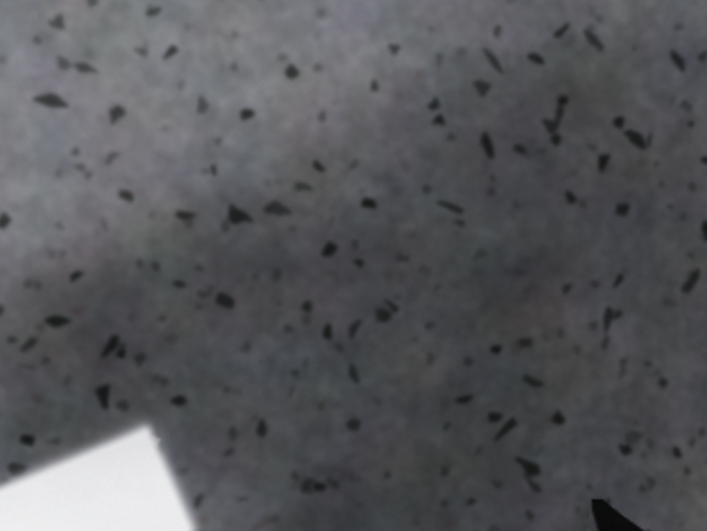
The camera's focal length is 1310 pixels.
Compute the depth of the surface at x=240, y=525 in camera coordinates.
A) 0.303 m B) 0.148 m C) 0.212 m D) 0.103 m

B

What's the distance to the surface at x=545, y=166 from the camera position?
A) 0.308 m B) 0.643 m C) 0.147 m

C

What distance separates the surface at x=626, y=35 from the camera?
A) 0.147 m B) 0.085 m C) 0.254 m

A

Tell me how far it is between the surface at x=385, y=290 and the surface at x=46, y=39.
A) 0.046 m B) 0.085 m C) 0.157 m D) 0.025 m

A

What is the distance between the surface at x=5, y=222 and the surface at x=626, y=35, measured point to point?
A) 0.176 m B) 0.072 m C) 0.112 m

B

